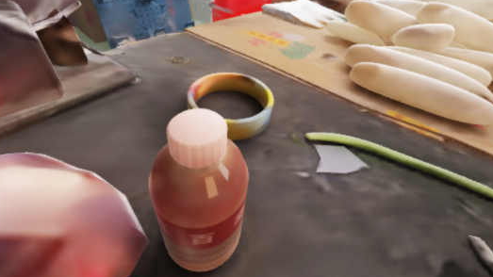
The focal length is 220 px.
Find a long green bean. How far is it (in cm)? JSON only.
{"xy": [448, 173], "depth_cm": 30.6}
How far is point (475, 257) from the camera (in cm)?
23.3
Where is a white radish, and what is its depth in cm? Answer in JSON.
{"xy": [477, 28], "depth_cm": 49.0}
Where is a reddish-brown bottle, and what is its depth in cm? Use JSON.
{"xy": [198, 200], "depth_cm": 14.1}
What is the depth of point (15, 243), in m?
0.139
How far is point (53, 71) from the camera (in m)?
0.317
